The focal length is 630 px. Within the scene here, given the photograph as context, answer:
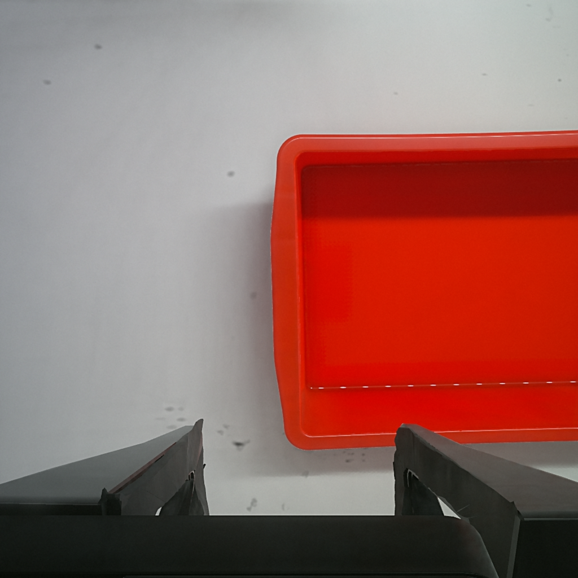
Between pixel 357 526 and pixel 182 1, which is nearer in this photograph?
pixel 357 526

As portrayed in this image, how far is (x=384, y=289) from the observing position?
12.55 inches

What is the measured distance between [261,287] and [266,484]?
4.23 inches

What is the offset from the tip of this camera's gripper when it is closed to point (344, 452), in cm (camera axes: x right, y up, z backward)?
(2.6, -4.7, -17.6)

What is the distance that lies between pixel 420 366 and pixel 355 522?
9.90 inches

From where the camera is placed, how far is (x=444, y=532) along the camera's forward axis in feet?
0.259

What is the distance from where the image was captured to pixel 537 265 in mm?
317

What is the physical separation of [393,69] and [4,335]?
24.0cm

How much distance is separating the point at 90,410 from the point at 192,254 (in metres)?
0.100

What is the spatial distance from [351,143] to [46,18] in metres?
0.168

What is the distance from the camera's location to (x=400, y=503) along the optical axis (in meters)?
0.150

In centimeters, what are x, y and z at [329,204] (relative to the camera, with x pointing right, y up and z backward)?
(2.0, 4.2, -31.3)

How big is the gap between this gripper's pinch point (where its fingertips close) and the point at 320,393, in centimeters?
16.1

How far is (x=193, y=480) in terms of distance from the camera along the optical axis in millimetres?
150

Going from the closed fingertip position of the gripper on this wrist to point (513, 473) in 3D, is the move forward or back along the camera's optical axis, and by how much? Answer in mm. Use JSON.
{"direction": "back", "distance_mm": 56}

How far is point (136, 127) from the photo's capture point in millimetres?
312

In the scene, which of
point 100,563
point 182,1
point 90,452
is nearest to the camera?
point 100,563

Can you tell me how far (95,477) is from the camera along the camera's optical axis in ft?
0.320

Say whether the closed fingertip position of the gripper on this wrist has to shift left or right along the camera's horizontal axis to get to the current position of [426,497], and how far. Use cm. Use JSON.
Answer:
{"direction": "right", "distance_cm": 2.9}

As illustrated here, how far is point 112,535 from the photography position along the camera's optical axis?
0.078m

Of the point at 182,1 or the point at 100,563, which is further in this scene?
the point at 182,1

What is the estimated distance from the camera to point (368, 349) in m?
0.323

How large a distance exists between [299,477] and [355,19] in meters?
0.237

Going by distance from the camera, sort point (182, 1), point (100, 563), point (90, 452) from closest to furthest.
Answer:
point (100, 563) → point (182, 1) → point (90, 452)

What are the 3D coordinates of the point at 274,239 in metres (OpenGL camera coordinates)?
(-0.006, 0.020, -0.260)

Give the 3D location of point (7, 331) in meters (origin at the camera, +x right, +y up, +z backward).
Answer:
(-0.147, -0.022, -0.327)
